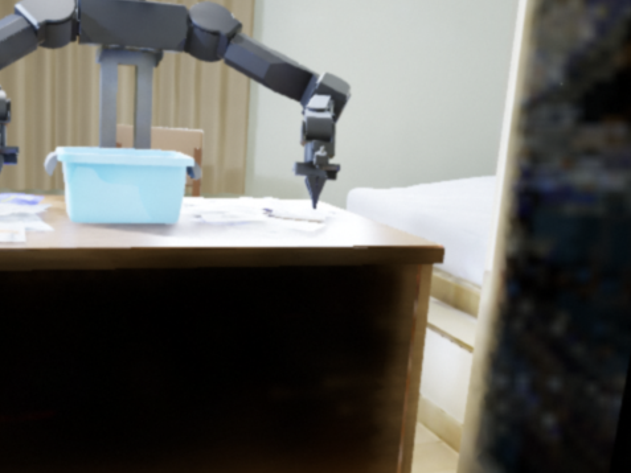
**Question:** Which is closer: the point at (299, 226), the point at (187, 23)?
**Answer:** point at (299, 226)

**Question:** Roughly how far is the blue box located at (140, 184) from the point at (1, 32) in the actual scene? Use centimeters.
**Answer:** 66

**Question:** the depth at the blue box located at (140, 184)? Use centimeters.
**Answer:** 138

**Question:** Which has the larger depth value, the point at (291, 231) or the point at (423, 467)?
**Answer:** point at (423, 467)

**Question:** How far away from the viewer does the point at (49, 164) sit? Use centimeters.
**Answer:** 134

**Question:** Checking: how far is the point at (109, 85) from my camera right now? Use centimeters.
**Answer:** 200

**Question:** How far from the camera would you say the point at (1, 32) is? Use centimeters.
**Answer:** 174

